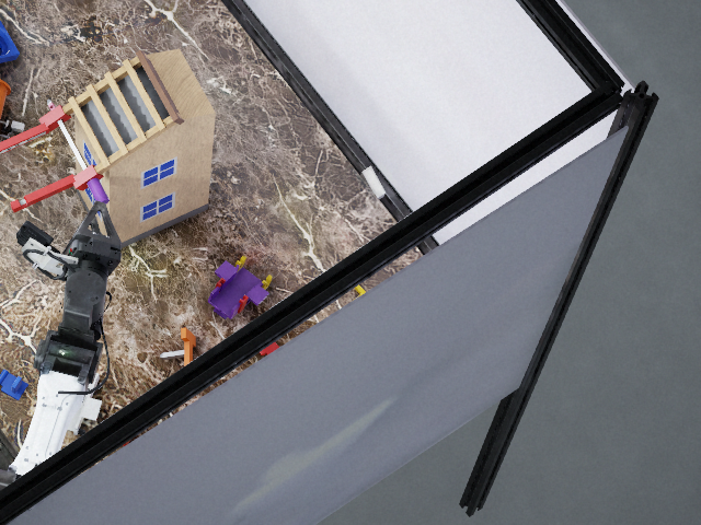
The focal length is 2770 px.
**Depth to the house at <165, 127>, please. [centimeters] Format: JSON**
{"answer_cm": 397}

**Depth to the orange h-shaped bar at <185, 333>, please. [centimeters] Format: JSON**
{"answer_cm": 423}

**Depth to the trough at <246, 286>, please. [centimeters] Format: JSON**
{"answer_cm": 430}

